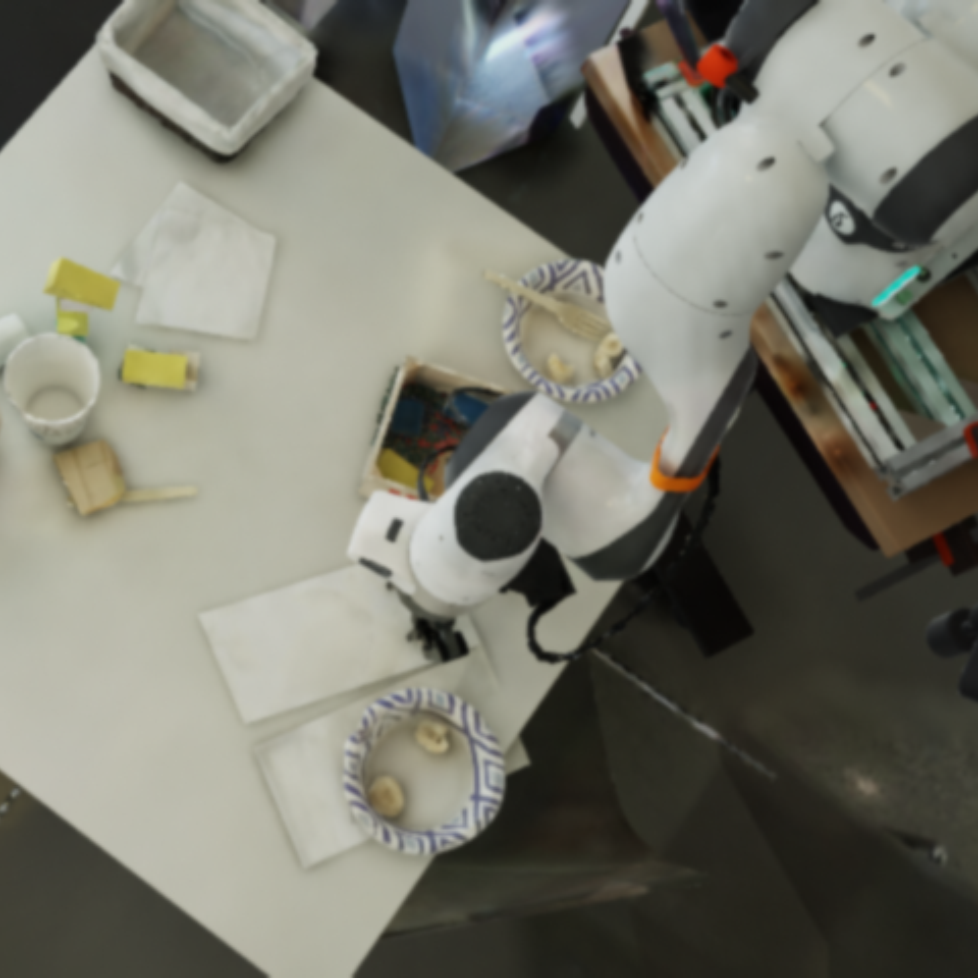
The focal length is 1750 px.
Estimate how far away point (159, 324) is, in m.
1.746
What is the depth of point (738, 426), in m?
2.550
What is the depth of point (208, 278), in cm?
176.4
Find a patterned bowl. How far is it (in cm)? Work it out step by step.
Location: (471, 756)
Edges: (424, 688), (424, 855)
Size in the image = 855 − 688 = 167 px
True size ≈ 15.3 cm
Depth = focal length × true size / size in the image = 1750 × 15.3 / 167 = 160.3 cm
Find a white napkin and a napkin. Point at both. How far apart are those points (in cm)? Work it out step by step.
White napkin: at (202, 241), depth ≈ 177.4 cm
Napkin: at (351, 616), depth ≈ 168.4 cm
Offset across the image ≈ 40.1 cm
Depth offset = 177.4 − 168.4 = 9.0 cm
Total distance = √(offset across the image² + depth offset²) = √(40.1² + 9.0²) = 41.1 cm
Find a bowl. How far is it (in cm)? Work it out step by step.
Location: (536, 339)
Edges: (503, 329), (623, 390)
Size in the image = √((623 − 503)² + (390 − 329)²) = 135 px
True size ≈ 13.3 cm
Depth = focal length × true size / size in the image = 1750 × 13.3 / 135 = 172.4 cm
